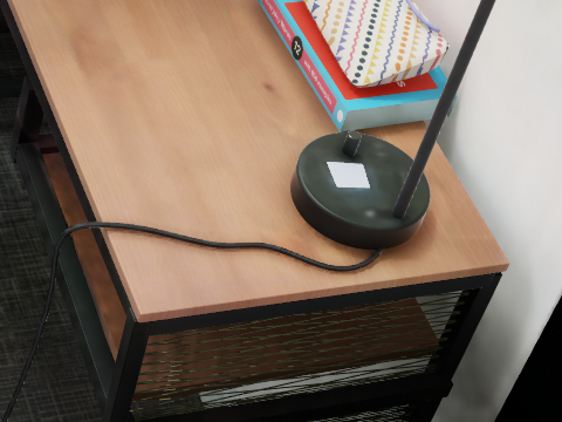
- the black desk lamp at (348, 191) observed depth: 1.43 meters
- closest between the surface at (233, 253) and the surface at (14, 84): the surface at (233, 253)
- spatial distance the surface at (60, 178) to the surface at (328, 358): 0.32 meters
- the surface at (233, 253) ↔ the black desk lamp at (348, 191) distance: 0.12 meters
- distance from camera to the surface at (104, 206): 1.39 meters
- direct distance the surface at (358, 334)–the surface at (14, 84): 1.14 meters
